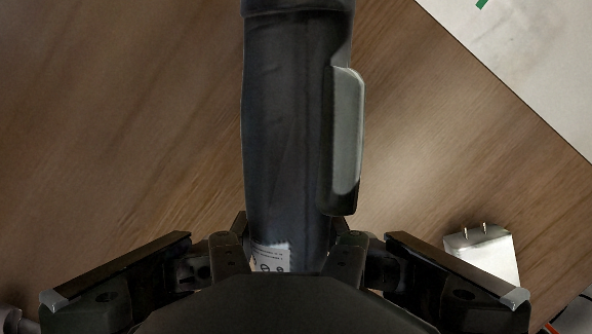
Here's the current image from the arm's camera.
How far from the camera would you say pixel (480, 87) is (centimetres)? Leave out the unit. 22.7
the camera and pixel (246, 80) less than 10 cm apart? no
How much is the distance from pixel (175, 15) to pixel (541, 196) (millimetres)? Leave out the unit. 276
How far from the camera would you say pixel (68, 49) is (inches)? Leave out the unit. 8.8
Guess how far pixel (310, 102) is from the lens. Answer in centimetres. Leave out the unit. 14.4
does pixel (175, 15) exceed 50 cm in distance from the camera no
